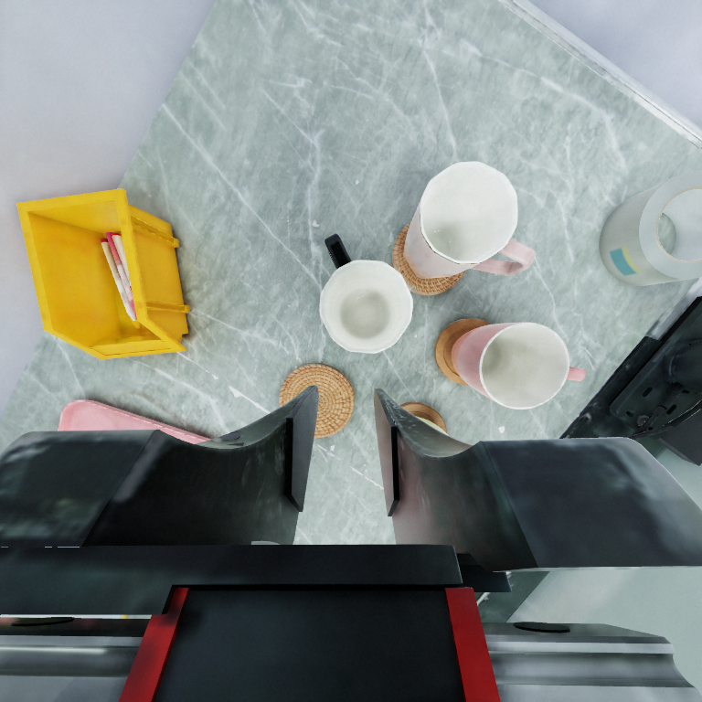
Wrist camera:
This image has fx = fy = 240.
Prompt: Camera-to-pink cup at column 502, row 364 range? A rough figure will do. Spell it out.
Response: Thirty-one centimetres.

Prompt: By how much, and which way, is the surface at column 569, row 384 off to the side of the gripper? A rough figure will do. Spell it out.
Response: Right thirty-one centimetres.

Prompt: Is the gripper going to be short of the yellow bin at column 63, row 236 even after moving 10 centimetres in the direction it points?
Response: Yes.

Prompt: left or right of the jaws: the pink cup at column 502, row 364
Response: Right.

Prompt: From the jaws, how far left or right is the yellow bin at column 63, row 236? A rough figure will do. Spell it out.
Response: Left thirty-four centimetres.

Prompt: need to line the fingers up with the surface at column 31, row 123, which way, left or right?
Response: Left.

